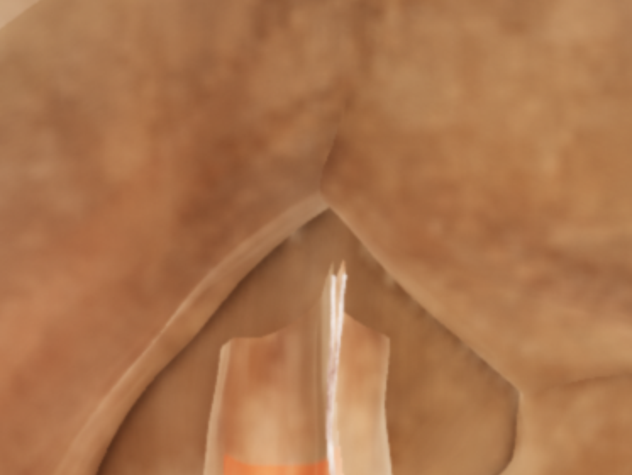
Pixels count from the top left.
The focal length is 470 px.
Looking through the camera, the spot at pixel 55,309 is about 12.4 cm away.
In this image, the depth of the spot at pixel 412,78 is roughly 8.7 cm.
The range from the camera to the spot at pixel 427,445 is 24.5 cm.
Relative to the camera, the spot at pixel 443,26 sits at a depth of 7.4 cm.
Checking the spot at pixel 149,70 against the spot at pixel 449,382, the farther from the camera turns out to be the spot at pixel 449,382.
From the lens, the spot at pixel 258,151 is about 12.5 cm away.
